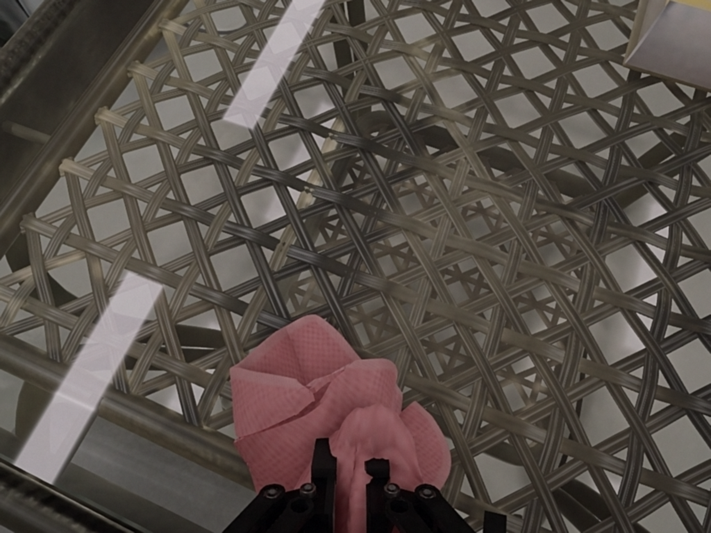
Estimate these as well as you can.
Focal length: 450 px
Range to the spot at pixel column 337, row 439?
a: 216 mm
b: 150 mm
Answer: b
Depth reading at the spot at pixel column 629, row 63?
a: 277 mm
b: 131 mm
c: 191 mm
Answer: a
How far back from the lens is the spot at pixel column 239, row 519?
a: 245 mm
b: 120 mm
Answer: b
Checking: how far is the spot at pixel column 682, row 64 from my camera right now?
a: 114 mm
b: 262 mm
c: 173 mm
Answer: b
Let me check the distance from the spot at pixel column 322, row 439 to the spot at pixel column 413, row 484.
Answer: 34 mm.
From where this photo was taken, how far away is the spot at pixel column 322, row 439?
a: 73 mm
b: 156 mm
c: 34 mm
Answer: b
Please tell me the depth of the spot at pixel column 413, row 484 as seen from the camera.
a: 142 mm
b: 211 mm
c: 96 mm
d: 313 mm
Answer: a
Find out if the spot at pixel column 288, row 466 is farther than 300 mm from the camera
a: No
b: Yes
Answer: a
